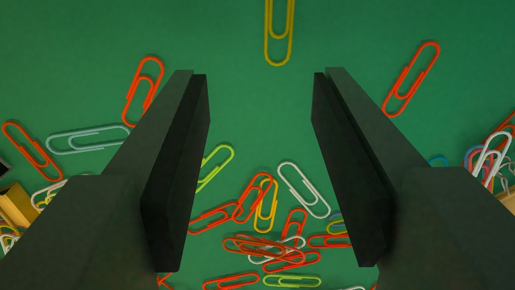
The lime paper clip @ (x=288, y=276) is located 4.3 inches from the end effector's fingertips.
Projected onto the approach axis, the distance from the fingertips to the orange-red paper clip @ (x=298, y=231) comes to 1.2 inches.
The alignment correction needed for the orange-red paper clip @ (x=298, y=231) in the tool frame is 0.7 inches right and 2.9 inches down.
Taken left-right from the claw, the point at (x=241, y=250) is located 0.3 inches left.
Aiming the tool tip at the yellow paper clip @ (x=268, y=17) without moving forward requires 0.1 inches right and 0.5 inches up.
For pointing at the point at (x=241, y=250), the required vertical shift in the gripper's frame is down.
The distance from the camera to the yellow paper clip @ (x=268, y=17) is 4.0 inches.
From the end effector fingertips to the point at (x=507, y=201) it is 4.5 inches.
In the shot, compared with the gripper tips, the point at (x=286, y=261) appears lower.
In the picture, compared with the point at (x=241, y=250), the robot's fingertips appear higher.
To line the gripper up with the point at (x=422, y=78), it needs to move 2.1 inches right.
